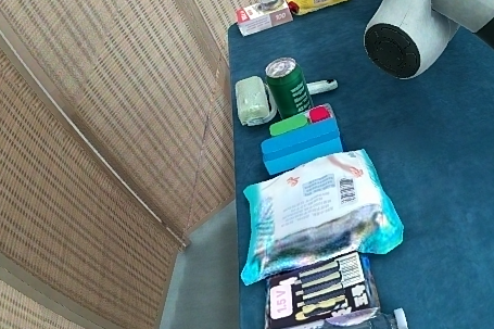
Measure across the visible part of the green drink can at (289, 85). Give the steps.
Actual size ~ 6.1 cm
Opposite edges: (271, 93), (304, 80)
Size in pixels = sqrt((304 - 271)**2 + (93 - 80)**2) = 35 px
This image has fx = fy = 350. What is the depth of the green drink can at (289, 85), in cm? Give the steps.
Distance = focal length * actual size / size in pixels = 350 * 6.1 / 35 = 61.0 cm
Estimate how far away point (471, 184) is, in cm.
38.5
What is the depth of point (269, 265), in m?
0.413
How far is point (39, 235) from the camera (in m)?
0.801
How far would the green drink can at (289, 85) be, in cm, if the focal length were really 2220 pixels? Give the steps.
Distance = focal length * actual size / size in pixels = 2220 * 6.1 / 35 = 386.9 cm
